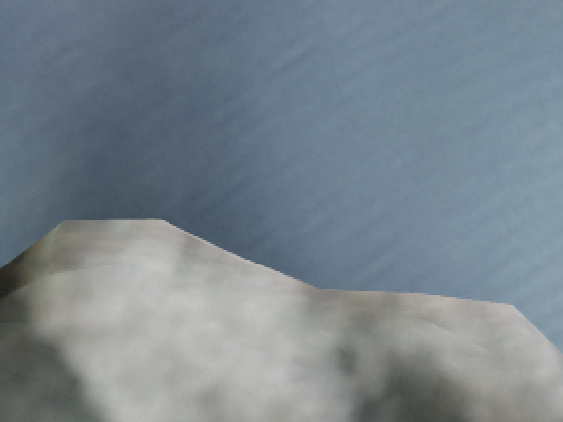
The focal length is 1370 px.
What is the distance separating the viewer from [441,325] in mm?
87

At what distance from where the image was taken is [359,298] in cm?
9.0

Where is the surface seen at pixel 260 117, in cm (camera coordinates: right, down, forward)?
(-0.2, -1.1, 15.6)

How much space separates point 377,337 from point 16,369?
0.022 metres

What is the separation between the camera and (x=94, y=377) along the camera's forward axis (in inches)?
3.19

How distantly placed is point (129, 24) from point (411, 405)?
84 mm

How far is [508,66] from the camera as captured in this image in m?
0.159

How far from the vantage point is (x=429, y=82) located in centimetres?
15.8

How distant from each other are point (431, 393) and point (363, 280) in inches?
2.72

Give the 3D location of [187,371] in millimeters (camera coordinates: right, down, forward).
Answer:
(-6, 10, 81)

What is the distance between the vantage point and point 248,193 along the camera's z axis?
6.07 inches

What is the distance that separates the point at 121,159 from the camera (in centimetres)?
15.4

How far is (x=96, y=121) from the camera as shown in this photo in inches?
6.08

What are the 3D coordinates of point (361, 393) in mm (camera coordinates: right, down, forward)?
(5, 11, 84)

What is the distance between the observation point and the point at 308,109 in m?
0.156
